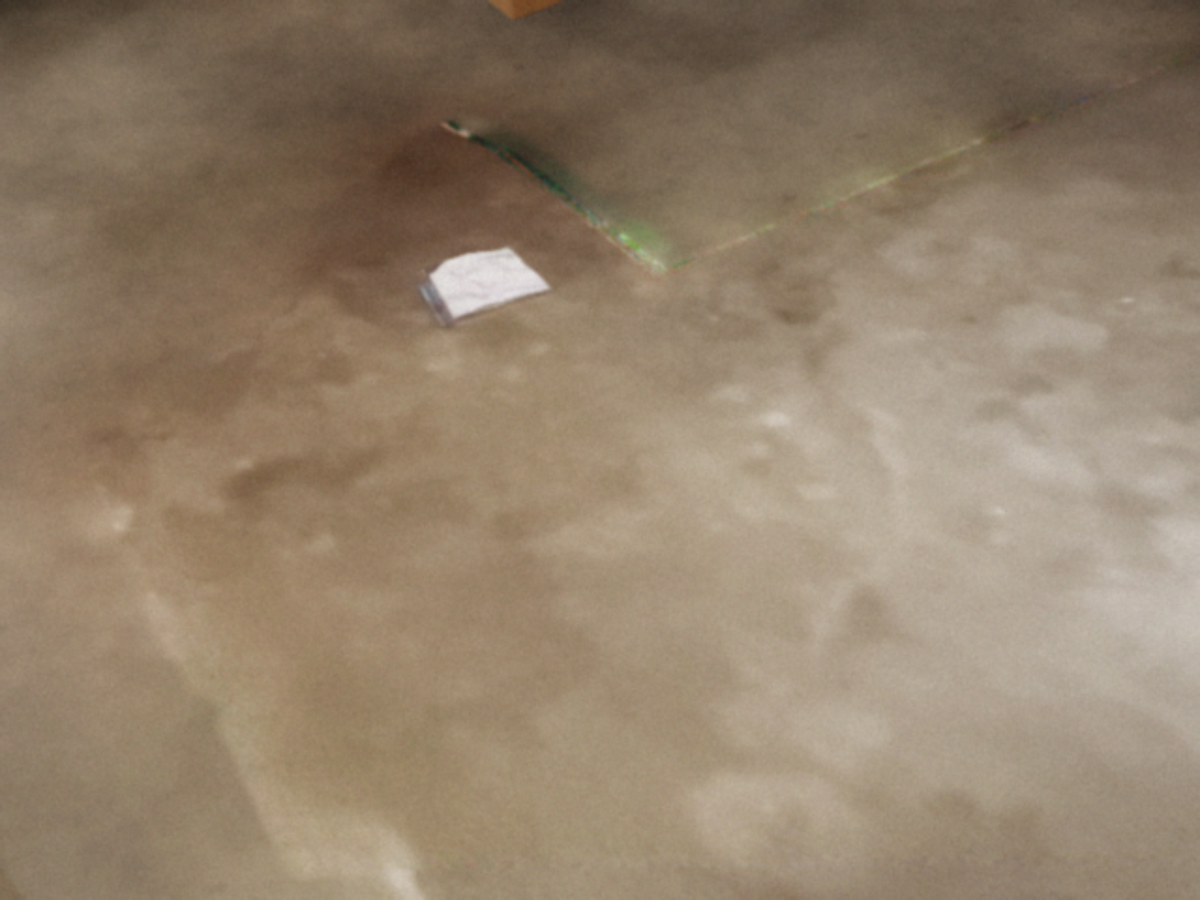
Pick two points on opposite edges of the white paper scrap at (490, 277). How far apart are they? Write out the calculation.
Real size ≈ 6.0 cm
Edge pixels: (437, 293), (528, 267)
Apparent size = sqrt((528 - 437)^2 + (293 - 267)^2) = 95 px
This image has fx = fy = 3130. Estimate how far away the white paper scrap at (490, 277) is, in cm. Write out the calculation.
Distance = focal length * real size / apparent size = 3130 * 6.0 / 95 = 197.7 cm
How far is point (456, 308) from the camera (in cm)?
188.9
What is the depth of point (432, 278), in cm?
191.7
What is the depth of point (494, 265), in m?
1.919
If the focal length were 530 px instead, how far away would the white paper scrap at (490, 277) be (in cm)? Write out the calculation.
Distance = focal length * real size / apparent size = 530 * 6.0 / 95 = 33.5 cm
